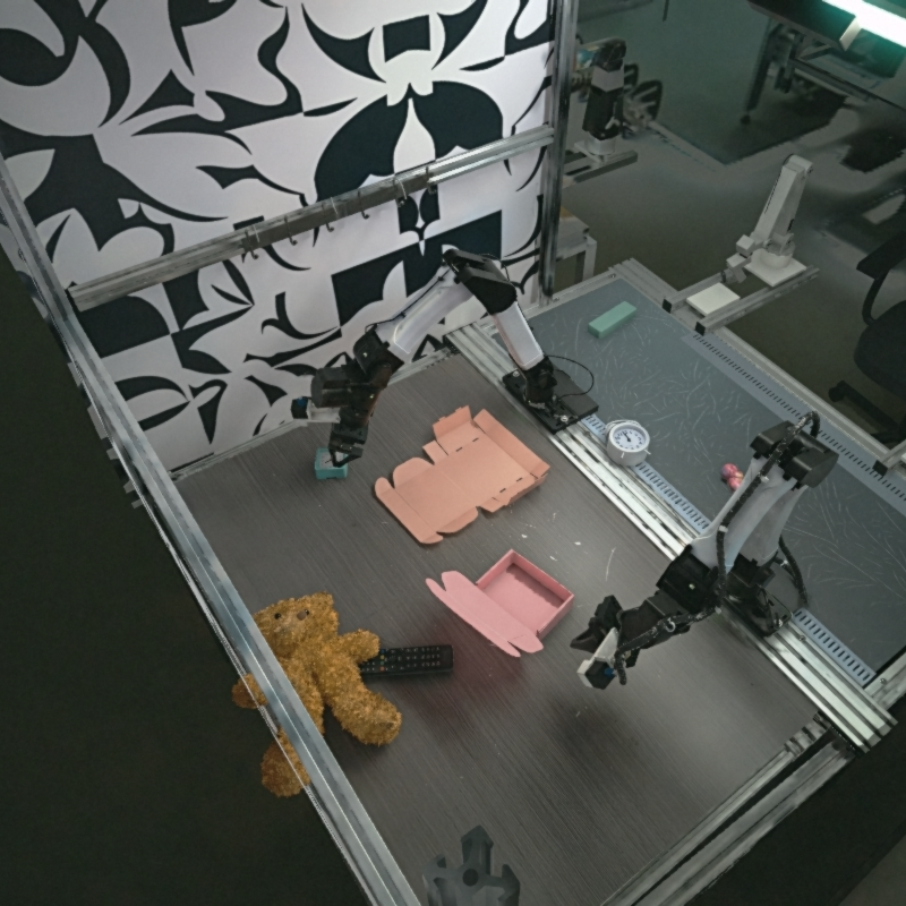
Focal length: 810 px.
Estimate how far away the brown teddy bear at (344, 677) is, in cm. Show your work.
True size ≈ 28.7 cm
Endpoints: (298, 599), (383, 743)
Size in the image = √((383 − 298)² + (743 − 599)²) = 167 px
Distance = focal length × true size / size in the image = 810 × 28.7 / 167 = 139.2 cm
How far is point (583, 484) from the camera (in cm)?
167.2
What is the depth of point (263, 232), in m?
1.431
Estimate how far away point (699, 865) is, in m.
1.237
